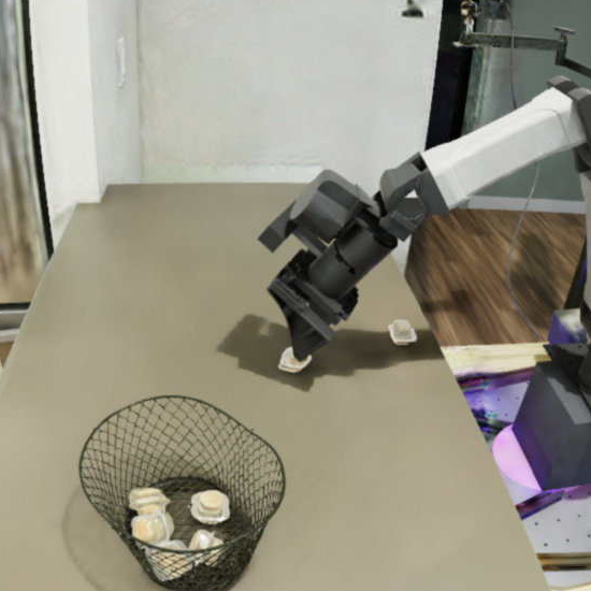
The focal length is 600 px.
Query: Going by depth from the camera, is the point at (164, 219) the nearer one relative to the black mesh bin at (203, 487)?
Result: No.
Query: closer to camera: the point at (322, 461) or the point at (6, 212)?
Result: The point at (322, 461).
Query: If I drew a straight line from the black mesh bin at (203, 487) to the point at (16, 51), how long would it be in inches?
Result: 35.7 inches.
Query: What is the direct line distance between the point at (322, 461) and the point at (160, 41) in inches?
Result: 58.8 inches.
